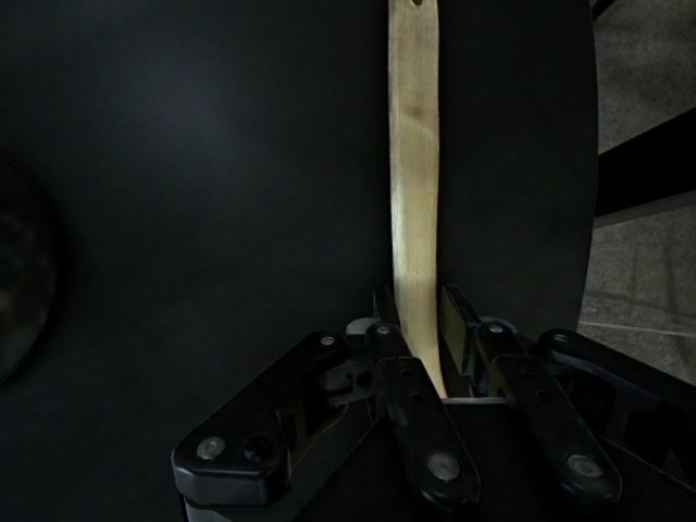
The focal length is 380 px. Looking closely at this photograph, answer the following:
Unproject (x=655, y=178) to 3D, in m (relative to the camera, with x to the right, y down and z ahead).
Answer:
(0.300, -0.080, 0.369)

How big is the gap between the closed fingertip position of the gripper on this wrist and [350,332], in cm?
4.6

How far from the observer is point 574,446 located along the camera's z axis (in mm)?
71

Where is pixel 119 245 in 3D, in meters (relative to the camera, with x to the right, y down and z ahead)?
(-0.105, -0.007, 0.173)

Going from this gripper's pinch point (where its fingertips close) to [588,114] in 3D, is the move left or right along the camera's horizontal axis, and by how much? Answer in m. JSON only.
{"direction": "right", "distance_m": 0.094}

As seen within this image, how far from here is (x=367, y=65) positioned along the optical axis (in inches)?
7.43

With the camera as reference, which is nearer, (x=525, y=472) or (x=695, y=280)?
(x=525, y=472)

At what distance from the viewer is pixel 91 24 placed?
181 mm

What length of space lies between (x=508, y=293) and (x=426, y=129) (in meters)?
0.09

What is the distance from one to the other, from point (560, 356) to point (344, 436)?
10.3cm

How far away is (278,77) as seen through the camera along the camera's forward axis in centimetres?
18.5

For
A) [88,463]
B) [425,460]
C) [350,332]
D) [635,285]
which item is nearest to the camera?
[425,460]

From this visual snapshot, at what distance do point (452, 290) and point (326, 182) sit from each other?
0.256 feet

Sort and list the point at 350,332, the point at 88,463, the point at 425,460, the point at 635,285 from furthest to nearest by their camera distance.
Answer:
the point at 635,285
the point at 88,463
the point at 350,332
the point at 425,460

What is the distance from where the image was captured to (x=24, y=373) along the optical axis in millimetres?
166

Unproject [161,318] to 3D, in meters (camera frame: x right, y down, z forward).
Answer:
(-0.085, 0.026, 0.171)

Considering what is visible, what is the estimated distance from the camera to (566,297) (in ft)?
0.61

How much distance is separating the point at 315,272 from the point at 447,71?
122mm

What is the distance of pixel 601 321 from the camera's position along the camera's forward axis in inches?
11.02

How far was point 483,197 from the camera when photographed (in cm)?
18.7

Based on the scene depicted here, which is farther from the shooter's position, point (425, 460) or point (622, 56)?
point (622, 56)

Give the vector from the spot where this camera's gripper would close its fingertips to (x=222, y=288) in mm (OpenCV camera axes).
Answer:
(-88, -7, 5)

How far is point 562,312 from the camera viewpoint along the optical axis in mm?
185

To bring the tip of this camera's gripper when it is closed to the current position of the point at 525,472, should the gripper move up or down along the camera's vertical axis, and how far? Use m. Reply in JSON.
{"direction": "down", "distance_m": 0.021}

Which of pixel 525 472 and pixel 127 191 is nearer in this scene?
pixel 525 472

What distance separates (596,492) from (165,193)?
18.4 centimetres

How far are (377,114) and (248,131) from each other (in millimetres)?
64
